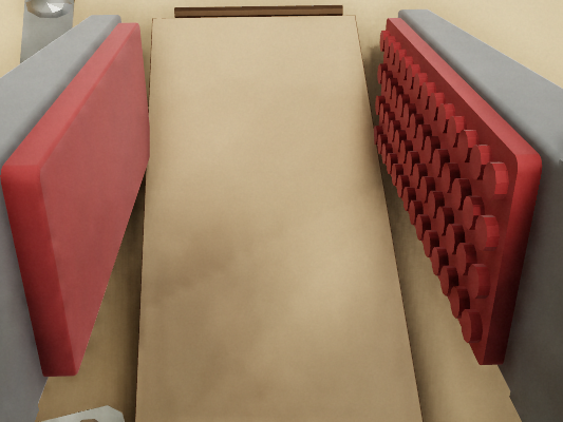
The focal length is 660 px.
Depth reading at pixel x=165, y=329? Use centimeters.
10.4 cm
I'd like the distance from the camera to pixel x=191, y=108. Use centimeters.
10.9 cm
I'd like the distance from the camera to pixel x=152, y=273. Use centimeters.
10.5 cm
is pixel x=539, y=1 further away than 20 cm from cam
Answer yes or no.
No
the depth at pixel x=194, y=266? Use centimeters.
10.5 cm
